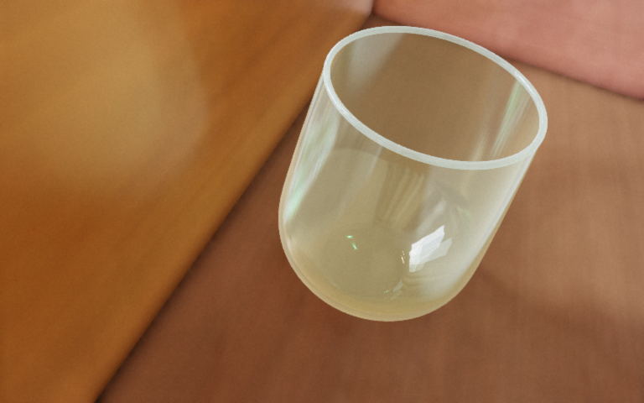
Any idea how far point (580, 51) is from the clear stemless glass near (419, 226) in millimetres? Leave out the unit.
331

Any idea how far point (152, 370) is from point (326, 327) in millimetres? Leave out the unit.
76

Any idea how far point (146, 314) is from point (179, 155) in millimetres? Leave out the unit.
72

